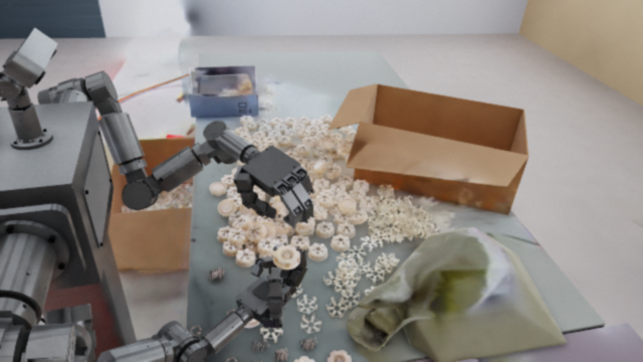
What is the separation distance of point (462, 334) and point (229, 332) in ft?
1.994

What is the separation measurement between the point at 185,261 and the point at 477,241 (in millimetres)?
1492

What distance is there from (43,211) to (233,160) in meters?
0.571

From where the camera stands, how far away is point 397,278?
4.416 feet

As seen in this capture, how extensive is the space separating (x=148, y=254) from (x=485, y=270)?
5.396 ft

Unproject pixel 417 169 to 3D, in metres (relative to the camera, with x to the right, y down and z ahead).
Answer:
(0.320, -0.039, 1.579)

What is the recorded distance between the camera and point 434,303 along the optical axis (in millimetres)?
1267

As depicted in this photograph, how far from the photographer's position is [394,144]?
1680 millimetres

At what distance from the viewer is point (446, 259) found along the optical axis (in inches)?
54.47

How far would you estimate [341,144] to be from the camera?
195.2 cm

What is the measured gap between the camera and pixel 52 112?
3.104ft

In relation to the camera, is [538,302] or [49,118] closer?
[49,118]

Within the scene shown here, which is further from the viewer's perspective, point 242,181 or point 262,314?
point 262,314

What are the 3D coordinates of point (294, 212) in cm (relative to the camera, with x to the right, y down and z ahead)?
(-5.9, 7.0, 104.6)

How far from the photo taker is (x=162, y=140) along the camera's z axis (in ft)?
8.849

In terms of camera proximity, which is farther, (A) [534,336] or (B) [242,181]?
(A) [534,336]

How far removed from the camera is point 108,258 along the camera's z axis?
3.390 ft
